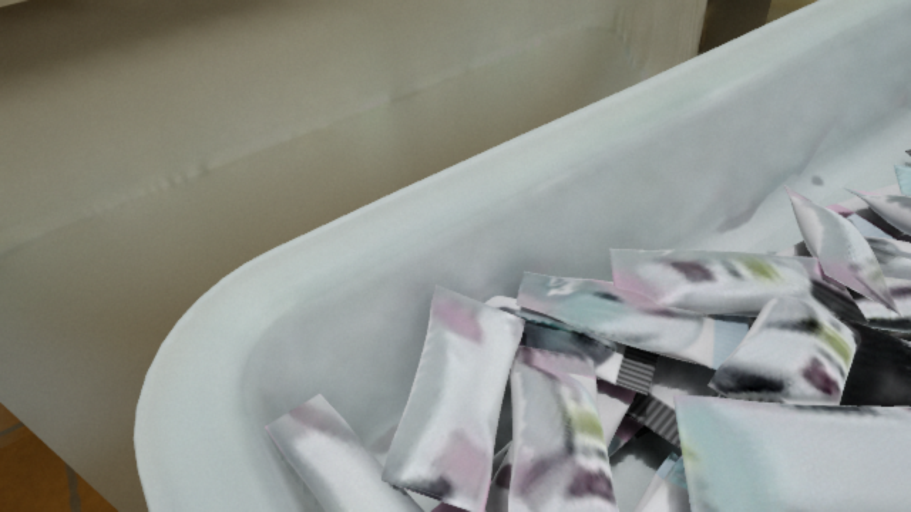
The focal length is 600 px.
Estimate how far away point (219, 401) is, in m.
0.13
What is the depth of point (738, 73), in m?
0.21
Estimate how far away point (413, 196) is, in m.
0.18
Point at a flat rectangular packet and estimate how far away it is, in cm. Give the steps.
Location: (427, 434)
Edge pixels: (412, 386), (499, 411)
Size in the image = √((499 − 412)² + (411 − 386)²) = 91 px
Physical size ≈ 2.1 cm
Depth = focal length × physical size ÷ size in the image = 600 × 2.1 ÷ 91 = 13.8 cm
